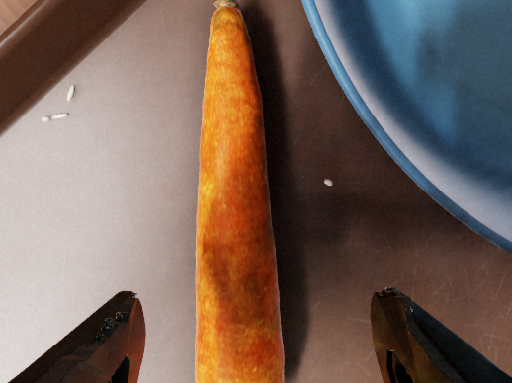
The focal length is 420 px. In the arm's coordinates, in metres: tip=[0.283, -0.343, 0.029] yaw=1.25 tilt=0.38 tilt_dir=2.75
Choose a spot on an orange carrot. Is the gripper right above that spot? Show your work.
Orange carrot: pixel (233, 126)
Where the gripper would land: (261, 271)
Offset right in the image ≈ -0.008 m
Offset up in the image ≈ 0.042 m
Image right, in the arm's axes = (cos(yaw), sin(yaw)) = (cos(1.25), sin(1.25)) = (0.315, 0.949)
Image up, in the arm's axes = (-sin(yaw), cos(yaw)) = (-0.949, 0.315)
Move = offset right · image right + offset up · image up = -0.008 · (0.315, 0.949) + 0.042 · (-0.949, 0.315) = (-0.042, 0.006) m
Target = tip + move = (0.283, -0.343) + (-0.042, 0.006) = (0.241, -0.337) m
Length of the move = √((-0.042)² + 0.006²) = 0.042 m
Lined up (within 0.02 m)? 0.042 ≥ 0.02, so no
